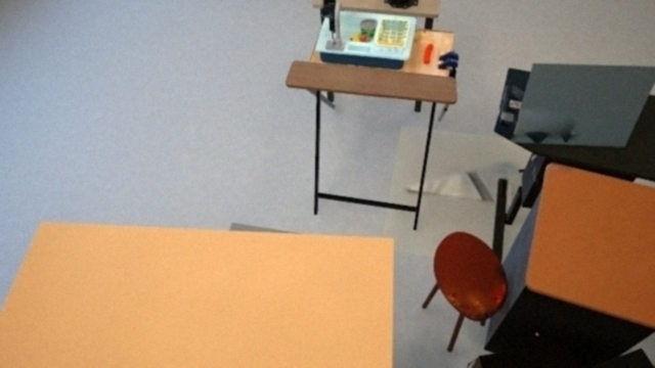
The scene depth at the light blue toy sink at (382,55) is 2.1 m.
Judging by eye, the stool at (475,262) is 2.0 m from the camera.
The 3D distance between the gray faucet at (338,38) and the surface at (618,121) comes to 1.1 m.
